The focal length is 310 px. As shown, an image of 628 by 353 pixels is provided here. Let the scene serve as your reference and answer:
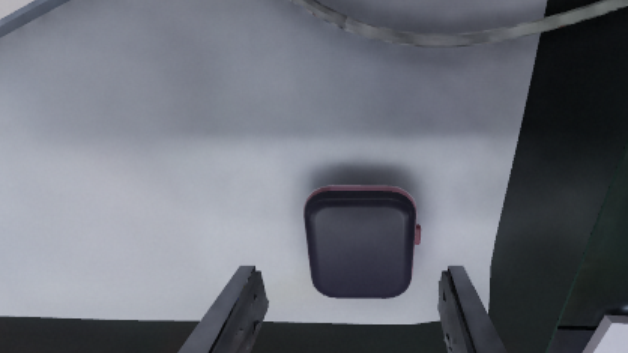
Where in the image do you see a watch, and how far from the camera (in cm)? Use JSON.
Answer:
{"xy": [367, 223], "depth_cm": 9.6}

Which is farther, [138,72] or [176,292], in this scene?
[176,292]

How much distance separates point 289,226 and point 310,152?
3.1 centimetres

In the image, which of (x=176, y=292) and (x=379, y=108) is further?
(x=176, y=292)

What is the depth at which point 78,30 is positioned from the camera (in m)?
0.106

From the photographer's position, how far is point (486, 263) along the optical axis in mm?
107

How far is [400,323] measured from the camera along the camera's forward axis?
12.6 cm

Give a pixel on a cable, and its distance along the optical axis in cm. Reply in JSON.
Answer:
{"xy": [394, 35], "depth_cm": 8.2}

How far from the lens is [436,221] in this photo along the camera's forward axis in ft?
0.347

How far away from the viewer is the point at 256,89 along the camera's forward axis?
0.101 metres

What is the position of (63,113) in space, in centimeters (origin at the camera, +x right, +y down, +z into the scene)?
(-7.5, -1.9, 11.8)

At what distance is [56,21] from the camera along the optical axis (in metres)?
0.106

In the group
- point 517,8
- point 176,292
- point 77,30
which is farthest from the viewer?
point 176,292

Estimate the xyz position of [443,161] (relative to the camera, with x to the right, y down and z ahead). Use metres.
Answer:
(0.045, -0.005, 0.097)

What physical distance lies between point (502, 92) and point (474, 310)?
2.53 inches

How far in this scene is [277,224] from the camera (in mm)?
120

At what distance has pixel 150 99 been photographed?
0.360 feet

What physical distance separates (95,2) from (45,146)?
53 mm

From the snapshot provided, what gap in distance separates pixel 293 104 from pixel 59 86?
0.233ft
